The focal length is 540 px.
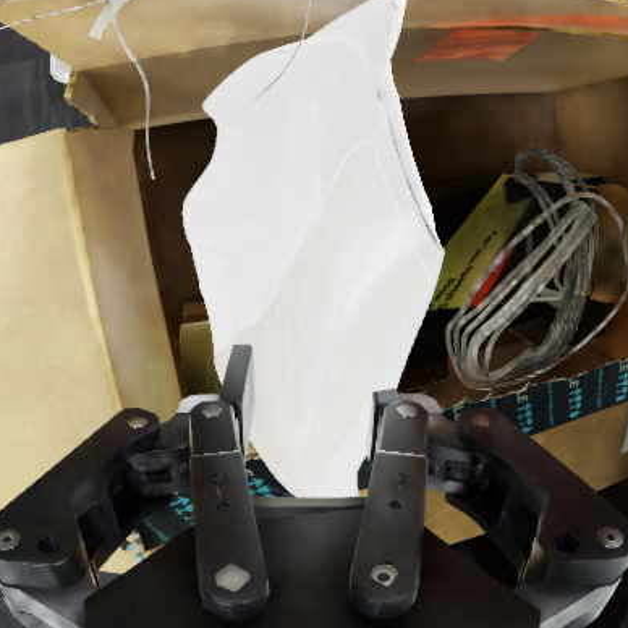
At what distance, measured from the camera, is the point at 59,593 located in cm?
9.0

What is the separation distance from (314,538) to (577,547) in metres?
0.052

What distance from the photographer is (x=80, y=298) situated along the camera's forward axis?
0.673 ft

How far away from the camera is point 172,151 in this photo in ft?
1.308

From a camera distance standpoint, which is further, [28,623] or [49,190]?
[49,190]

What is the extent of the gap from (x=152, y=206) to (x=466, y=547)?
1.129ft

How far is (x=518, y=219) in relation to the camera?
32.5 cm

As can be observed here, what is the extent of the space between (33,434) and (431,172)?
1.190 feet

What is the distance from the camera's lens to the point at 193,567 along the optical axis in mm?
95

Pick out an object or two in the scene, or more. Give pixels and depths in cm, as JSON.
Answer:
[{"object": "white coil", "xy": [578, 275], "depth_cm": 32.5}]

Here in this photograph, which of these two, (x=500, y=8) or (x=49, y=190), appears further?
(x=49, y=190)

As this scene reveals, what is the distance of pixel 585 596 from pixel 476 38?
0.231 meters

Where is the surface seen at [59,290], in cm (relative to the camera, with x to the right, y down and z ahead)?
(-10.4, -0.8, 20.5)

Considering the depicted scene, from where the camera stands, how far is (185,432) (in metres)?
0.137

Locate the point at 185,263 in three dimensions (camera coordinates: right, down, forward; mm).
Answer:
(-104, -40, 427)

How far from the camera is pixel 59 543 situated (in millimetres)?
94

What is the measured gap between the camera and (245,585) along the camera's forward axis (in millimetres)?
83
